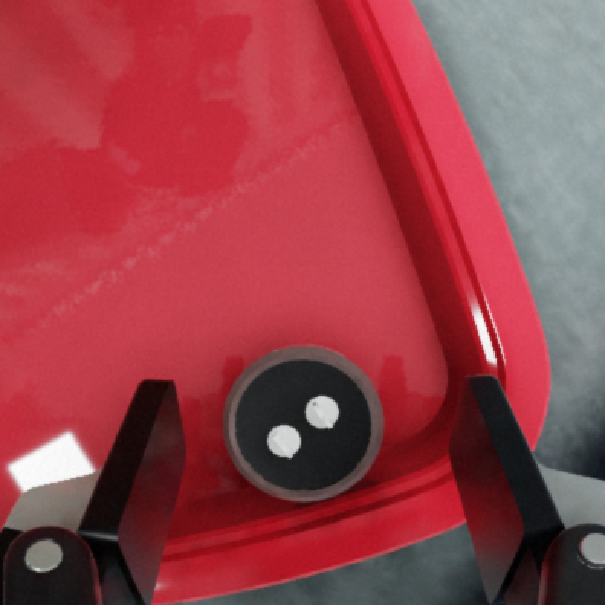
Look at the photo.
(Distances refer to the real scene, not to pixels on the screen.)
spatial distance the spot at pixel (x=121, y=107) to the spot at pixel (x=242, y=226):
55 mm
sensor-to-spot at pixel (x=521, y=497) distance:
68 mm
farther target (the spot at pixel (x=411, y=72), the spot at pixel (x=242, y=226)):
The spot at pixel (x=242, y=226)
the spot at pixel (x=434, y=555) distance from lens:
146 mm
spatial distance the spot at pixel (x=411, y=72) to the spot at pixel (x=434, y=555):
137 mm
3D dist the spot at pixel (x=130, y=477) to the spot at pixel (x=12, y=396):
97 mm
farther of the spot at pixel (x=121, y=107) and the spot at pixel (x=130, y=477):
The spot at pixel (x=121, y=107)
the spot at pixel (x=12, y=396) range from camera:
147 mm
